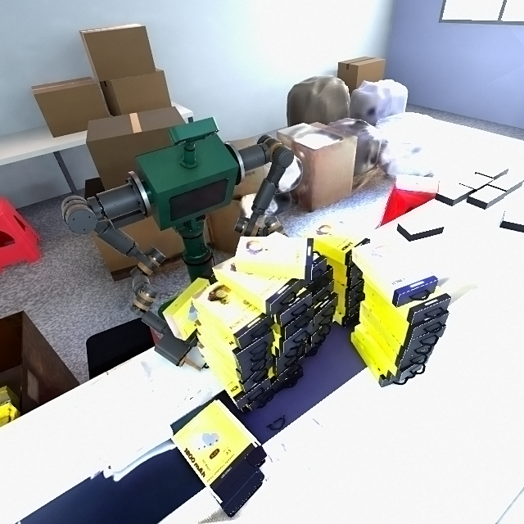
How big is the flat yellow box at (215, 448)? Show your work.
Actual size: about 24.3 cm
Edges: (191, 420), (251, 490)
Apparent size = sqrt((251 - 191)^2 + (490 - 420)^2) = 92 px
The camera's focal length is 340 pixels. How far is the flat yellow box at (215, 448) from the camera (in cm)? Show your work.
Depth = focal length * actual size / apparent size = 340 * 24.3 / 92 = 89.8 cm
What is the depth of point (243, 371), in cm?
81.8
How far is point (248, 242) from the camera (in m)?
0.835
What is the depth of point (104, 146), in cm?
201.1
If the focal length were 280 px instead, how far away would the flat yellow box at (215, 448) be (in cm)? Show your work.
Depth = focal length * actual size / apparent size = 280 * 24.3 / 92 = 74.0 cm
